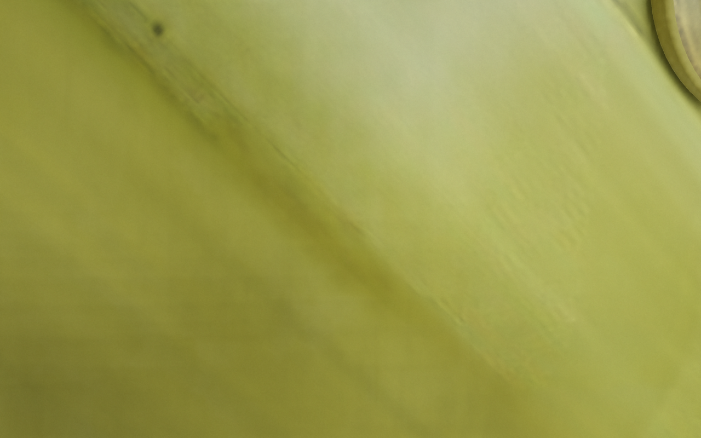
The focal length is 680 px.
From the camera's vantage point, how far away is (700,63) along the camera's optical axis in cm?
15.0

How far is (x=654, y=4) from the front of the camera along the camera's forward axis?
0.151m

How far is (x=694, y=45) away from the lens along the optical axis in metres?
0.148

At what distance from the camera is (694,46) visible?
148 mm

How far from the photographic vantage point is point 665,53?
0.511ft

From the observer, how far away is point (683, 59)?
0.491 feet

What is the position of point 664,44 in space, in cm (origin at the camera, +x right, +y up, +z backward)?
(7.1, 3.9, -15.4)

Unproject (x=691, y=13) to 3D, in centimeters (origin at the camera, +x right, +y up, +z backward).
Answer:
(7.3, 4.4, -14.6)

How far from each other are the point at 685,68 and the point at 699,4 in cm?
1.3

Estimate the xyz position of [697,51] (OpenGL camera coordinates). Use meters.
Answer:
(0.076, 0.037, -0.149)

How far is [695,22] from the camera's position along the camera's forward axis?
14.7cm

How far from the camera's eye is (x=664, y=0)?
0.480 feet

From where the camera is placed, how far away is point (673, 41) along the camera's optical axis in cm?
14.9
